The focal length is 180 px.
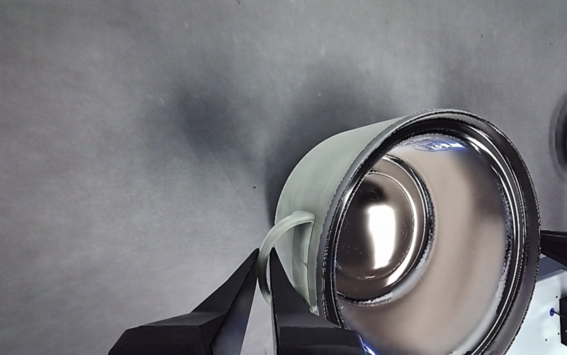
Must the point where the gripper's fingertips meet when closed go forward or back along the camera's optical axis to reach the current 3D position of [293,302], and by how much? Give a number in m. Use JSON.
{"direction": "back", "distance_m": 0.052}

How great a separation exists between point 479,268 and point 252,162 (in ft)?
0.944

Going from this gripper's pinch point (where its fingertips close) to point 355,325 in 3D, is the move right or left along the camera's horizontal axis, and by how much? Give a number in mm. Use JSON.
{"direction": "right", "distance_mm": 84}

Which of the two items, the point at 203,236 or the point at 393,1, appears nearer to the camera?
the point at 203,236

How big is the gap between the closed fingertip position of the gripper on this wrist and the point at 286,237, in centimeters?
3.5

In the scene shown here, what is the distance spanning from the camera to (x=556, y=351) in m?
0.434

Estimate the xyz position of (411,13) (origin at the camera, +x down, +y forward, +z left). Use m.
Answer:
(-0.273, 0.301, -0.214)

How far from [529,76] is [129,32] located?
0.724m

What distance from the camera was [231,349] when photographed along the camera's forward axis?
0.270ft

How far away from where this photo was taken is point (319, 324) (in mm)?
61

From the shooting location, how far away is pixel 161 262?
22.0cm

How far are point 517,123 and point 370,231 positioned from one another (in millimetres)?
458

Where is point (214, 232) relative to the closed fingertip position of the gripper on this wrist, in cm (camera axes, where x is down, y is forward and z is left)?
(1.4, 9.8, 7.6)

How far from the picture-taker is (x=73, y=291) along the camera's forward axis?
0.651 feet

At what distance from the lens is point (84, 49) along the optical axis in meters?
0.193

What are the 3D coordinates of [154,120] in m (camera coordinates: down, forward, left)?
(-0.067, 0.212, 0.152)

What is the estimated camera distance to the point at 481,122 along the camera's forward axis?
0.150 meters

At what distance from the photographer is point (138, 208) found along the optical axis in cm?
21.1

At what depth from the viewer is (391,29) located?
11.49 inches

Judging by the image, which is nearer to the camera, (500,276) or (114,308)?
(500,276)

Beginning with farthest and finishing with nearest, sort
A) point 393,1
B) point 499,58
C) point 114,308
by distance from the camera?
1. point 499,58
2. point 393,1
3. point 114,308

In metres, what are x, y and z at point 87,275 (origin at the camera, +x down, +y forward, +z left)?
(0.110, 0.201, 0.219)

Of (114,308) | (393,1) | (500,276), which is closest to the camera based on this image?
(500,276)

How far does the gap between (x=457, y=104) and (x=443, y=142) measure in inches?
10.36

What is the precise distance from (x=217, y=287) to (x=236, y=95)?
0.829 feet

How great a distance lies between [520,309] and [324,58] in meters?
0.356
